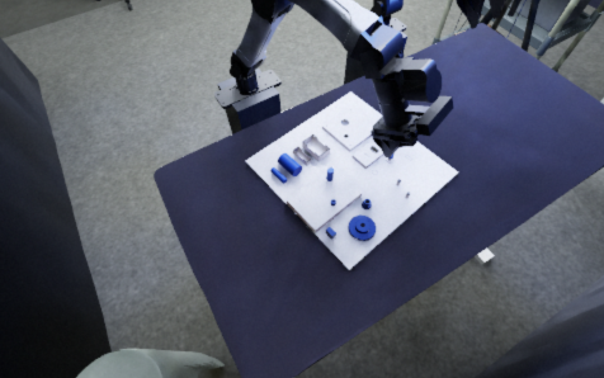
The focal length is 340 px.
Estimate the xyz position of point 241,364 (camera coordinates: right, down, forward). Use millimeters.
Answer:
(-114, 332, 640)

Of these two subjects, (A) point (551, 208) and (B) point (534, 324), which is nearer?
(B) point (534, 324)

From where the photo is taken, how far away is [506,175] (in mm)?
846

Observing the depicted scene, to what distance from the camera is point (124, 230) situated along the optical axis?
6.071 feet

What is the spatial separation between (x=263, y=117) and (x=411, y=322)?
117.4 centimetres

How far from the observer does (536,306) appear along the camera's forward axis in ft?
5.242

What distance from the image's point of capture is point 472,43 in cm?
111.6

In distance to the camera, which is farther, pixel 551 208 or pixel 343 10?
pixel 551 208

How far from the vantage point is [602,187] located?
1.927 m

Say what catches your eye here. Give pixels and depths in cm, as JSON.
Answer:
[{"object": "large blue cylinder", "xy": [287, 165], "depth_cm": 83.4}, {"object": "white task board", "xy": [392, 203], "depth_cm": 80.5}]

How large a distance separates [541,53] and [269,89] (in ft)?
5.212

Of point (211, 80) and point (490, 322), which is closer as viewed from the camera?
point (490, 322)

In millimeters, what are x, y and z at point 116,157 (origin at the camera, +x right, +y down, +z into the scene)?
(-1156, -193, 2110)

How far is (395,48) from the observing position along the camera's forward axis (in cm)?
60.1

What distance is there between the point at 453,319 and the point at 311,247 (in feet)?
3.834

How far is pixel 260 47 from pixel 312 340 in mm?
669

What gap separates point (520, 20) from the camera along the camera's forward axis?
6.114ft

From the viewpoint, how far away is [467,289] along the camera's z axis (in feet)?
5.395
